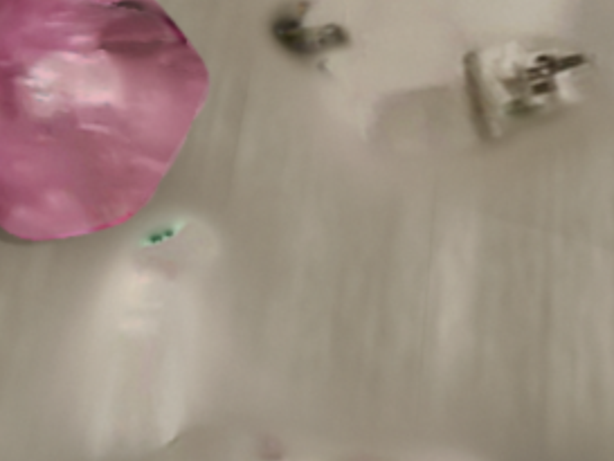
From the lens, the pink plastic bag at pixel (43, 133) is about 78.2 centimeters away.
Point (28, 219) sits 78.3 centimeters from the camera.
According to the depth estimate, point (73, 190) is 78.6 centimeters from the camera.
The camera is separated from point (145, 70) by 83.4 centimeters.
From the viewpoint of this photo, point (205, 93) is 87.7 centimeters away.
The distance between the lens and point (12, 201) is 78.2 centimeters.
